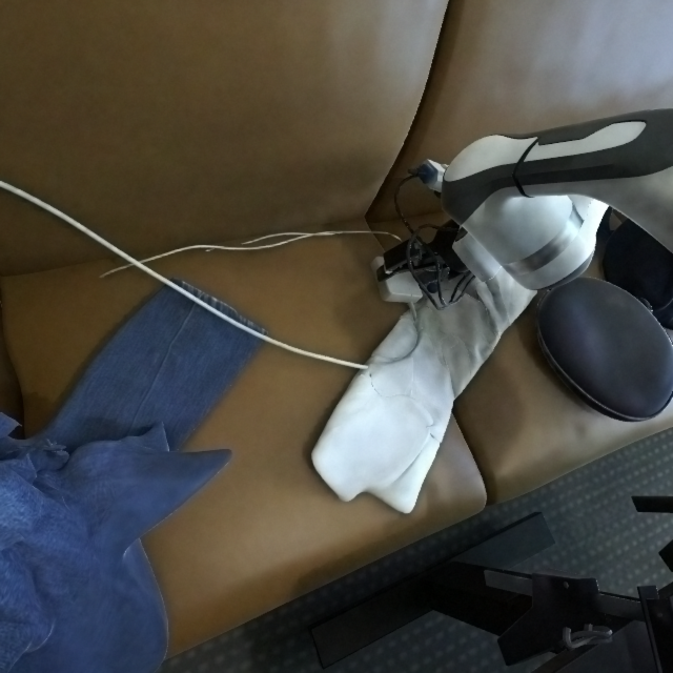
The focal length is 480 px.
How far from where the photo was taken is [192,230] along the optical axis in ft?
2.189

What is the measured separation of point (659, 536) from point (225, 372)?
125.5 cm

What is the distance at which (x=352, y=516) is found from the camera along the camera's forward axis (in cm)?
62.1

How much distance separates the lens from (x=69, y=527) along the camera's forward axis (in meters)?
0.376

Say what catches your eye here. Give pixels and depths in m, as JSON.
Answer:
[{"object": "white cable", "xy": [120, 253], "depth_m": 0.563}, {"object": "white cloth", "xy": [376, 450], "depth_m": 0.630}, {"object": "dark hard case", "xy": [617, 376], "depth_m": 0.713}]

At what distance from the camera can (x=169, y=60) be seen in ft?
1.513

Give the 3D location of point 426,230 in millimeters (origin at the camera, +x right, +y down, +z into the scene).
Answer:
(164, -193, 873)

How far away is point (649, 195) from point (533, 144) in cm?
12.1

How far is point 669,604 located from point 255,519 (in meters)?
0.416

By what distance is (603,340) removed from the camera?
721 mm

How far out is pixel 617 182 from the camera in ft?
1.119

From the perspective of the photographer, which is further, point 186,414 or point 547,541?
point 547,541

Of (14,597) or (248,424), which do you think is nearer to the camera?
(14,597)

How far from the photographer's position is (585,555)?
117.1 cm

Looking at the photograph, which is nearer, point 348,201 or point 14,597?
point 14,597

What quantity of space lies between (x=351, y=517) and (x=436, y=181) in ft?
1.483

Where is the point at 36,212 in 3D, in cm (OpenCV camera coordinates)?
(-34.1, -14.1, 54.4)

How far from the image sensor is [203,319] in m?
0.624
